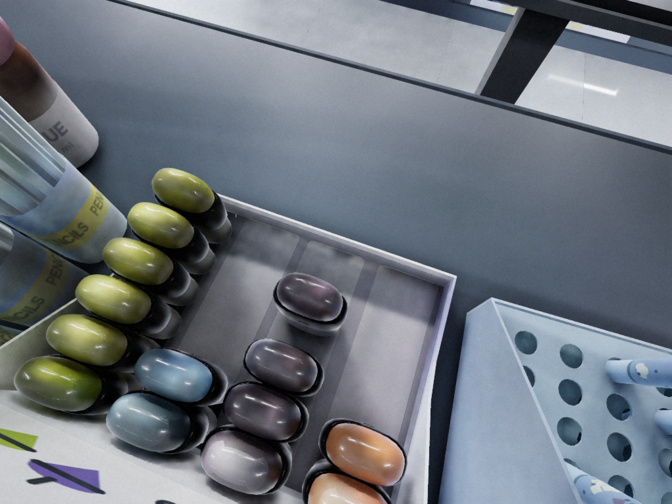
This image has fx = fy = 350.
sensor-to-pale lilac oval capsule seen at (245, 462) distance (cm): 13
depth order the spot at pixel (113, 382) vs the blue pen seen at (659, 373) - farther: spot at pixel (113, 382)
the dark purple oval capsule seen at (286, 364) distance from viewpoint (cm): 14
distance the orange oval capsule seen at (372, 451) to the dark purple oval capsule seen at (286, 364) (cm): 5
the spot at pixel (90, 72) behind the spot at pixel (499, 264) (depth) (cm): 5
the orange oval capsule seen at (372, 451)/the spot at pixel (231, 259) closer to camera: orange oval capsule seen at (372, 451)
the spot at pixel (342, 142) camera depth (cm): 26
